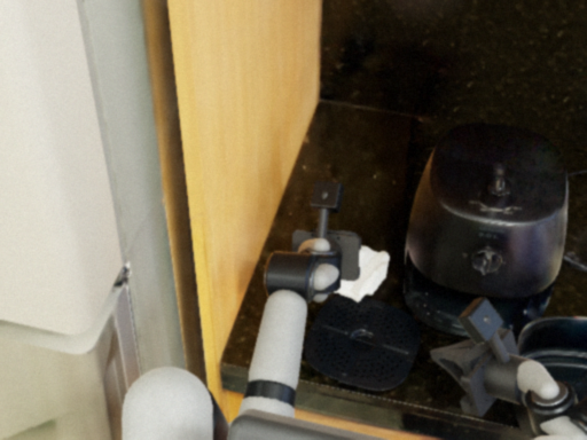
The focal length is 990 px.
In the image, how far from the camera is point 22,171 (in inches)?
36.81

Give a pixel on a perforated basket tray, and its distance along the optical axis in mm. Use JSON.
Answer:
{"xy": [372, 332], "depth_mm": 1465}

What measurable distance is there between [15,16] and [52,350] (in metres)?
0.463

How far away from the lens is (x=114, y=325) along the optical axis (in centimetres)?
119.2

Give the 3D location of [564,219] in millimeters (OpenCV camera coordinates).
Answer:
(366, -1, 1332)

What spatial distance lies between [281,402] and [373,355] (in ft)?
0.924

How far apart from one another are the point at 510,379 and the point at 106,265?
502 millimetres

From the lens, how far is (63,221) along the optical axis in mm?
991

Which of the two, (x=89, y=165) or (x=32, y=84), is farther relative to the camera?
(x=89, y=165)

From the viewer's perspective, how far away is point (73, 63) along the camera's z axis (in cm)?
93.5

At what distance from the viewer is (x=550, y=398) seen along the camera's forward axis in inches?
44.63

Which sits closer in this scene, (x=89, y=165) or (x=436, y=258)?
(x=89, y=165)

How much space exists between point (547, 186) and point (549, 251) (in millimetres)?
88

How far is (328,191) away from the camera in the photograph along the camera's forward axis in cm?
140.6

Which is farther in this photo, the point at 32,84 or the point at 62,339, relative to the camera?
the point at 62,339

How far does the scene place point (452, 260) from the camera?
1337 mm

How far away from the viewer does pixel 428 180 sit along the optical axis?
1.351 metres

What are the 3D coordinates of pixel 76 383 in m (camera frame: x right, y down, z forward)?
(-0.260, 0.195, 1.179)
